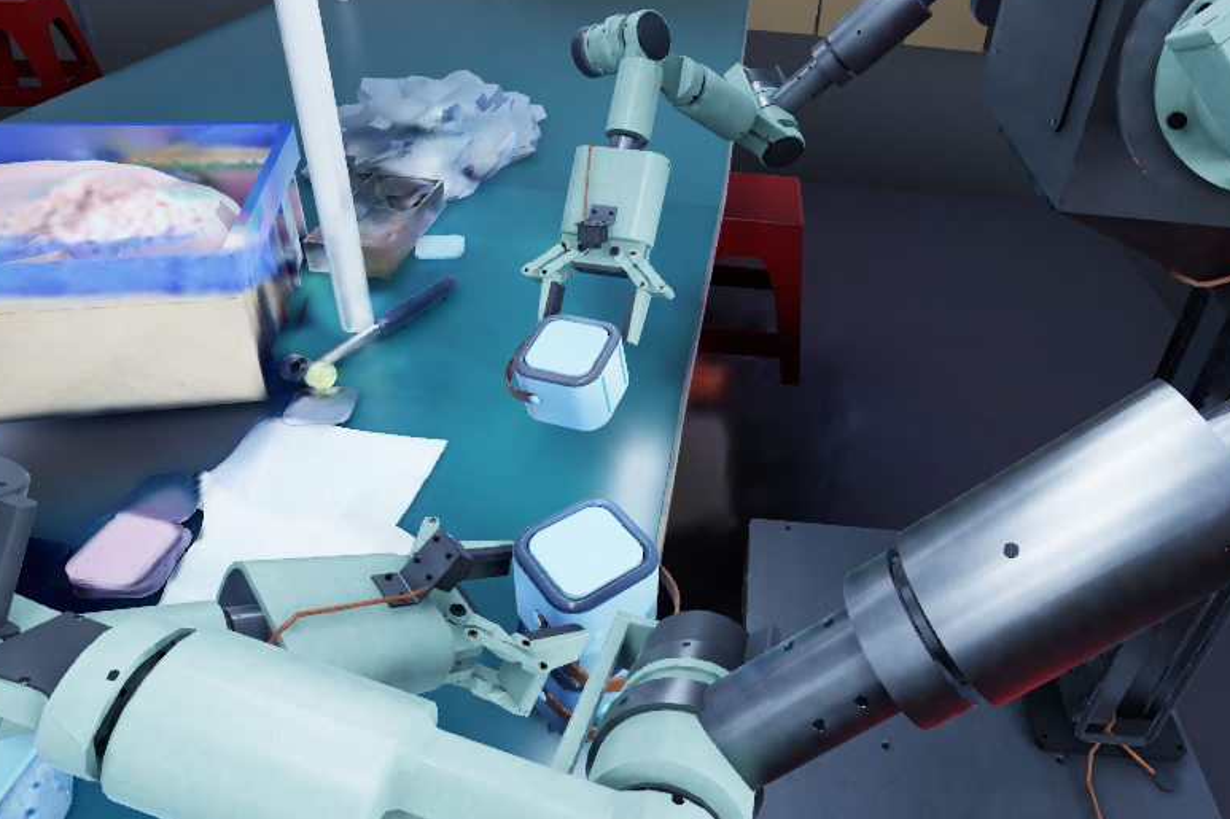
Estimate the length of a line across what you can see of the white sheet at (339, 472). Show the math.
Real size: about 19.5 cm
Edge pixels: (227, 457), (421, 484)
Apparent size = sqrt((421 - 227)^2 + (484 - 457)^2) = 196 px
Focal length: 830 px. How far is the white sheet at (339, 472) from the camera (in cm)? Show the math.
Distance = focal length * real size / apparent size = 830 * 19.5 / 196 = 82.6 cm
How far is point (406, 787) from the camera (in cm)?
29.9
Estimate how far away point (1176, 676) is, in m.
1.03
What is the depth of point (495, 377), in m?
0.96
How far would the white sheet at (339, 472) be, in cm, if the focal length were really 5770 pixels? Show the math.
Distance = focal length * real size / apparent size = 5770 * 19.5 / 196 = 574.1 cm
